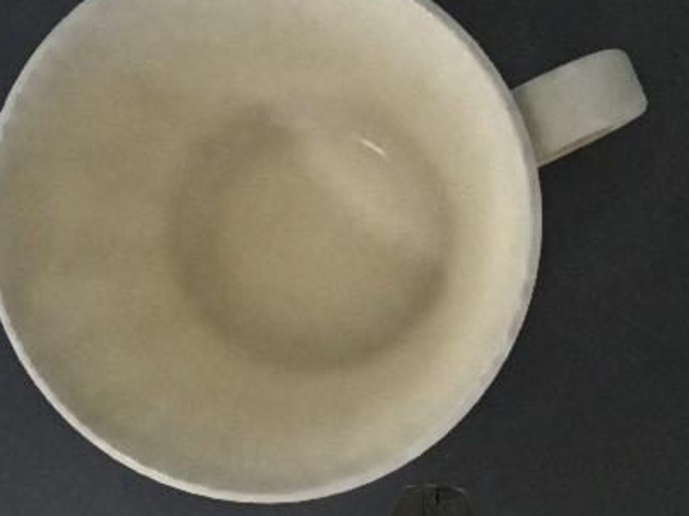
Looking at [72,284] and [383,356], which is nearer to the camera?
[72,284]

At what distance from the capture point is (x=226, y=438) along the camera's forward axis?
0.519ft

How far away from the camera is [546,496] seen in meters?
0.200

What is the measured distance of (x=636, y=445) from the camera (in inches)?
7.79

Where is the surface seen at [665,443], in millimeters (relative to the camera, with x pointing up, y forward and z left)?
(-44, 197, -76)

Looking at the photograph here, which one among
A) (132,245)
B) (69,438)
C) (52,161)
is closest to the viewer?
(52,161)

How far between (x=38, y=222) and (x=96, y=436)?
0.128 ft

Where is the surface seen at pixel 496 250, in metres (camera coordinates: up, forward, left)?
(0.001, 0.155, -0.027)

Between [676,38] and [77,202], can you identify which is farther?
[676,38]

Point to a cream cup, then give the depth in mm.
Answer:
[207, 322], 196 mm

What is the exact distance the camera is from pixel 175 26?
15.8 centimetres

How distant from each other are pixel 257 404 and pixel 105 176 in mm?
53

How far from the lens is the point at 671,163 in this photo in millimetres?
197

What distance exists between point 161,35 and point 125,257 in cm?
4.7

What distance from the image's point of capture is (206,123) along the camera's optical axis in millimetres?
192

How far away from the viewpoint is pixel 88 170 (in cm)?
16.8

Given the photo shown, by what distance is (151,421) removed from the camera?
0.504ft

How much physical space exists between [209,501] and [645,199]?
125 millimetres
